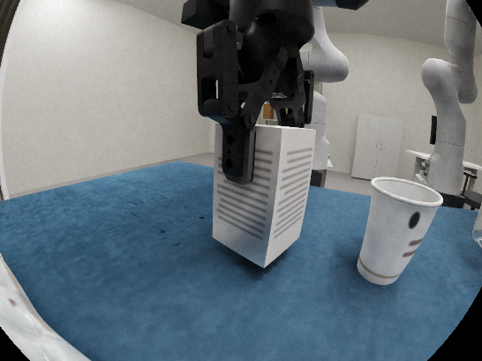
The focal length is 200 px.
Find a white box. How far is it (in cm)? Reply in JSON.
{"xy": [277, 191], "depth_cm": 12.6}
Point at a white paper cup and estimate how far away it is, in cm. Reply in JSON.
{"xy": [384, 255], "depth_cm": 11.2}
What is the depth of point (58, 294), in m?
0.09
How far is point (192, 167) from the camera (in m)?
0.53
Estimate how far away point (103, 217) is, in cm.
22.2
